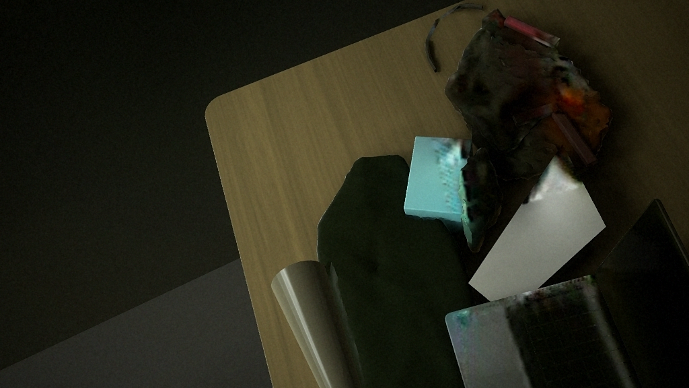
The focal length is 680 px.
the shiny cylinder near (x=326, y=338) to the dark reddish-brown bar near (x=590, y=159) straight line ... 53 centimeters
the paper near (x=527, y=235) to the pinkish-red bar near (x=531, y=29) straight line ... 44 centimeters
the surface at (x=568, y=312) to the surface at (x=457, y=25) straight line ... 69 centimeters
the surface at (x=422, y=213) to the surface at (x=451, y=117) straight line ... 25 centimeters
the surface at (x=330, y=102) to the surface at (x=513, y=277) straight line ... 55 centimeters
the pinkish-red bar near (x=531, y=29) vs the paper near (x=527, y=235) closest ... the paper
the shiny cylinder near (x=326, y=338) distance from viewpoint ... 106 centimeters
